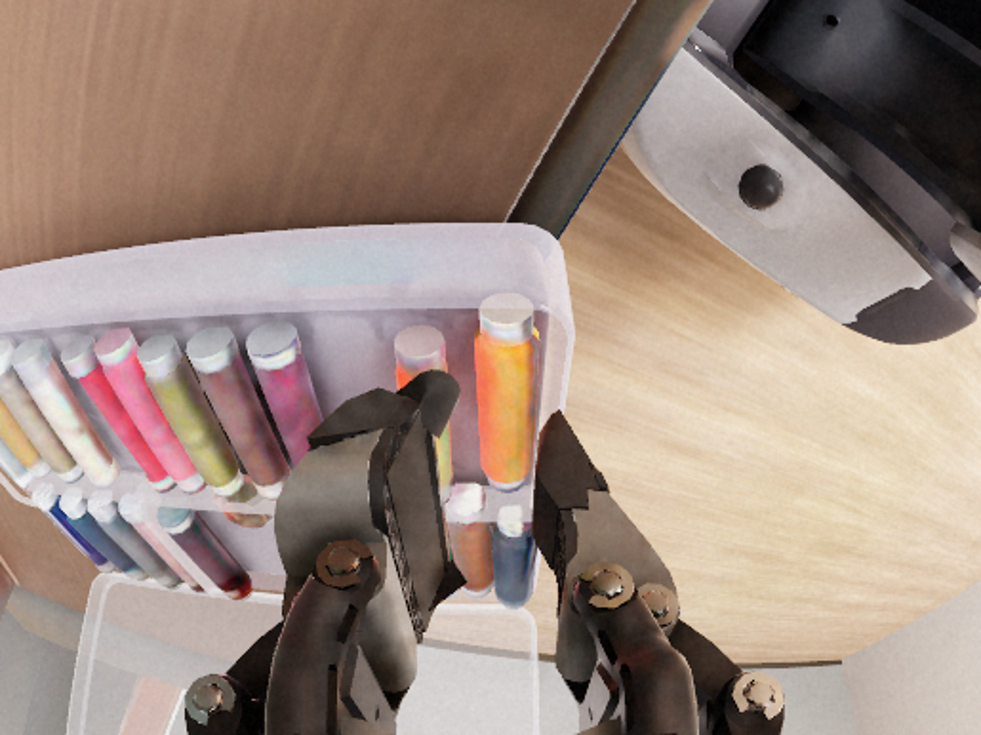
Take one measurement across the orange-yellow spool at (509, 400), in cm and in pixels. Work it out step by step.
Real size ≈ 1.5 cm
Opposite edges: (478, 400), (537, 400)
Size in pixels = 537 - 478 = 59 px
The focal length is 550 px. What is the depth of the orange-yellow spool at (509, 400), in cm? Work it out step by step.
Depth = focal length · real size / size in pixels = 550 · 1.5 / 59 = 14.0 cm
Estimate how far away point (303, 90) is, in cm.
11.4
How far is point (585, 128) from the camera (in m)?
0.142
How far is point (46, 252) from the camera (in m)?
0.138
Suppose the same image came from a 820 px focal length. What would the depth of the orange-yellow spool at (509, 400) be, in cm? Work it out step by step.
Depth = focal length · real size / size in pixels = 820 · 1.5 / 59 = 20.8 cm
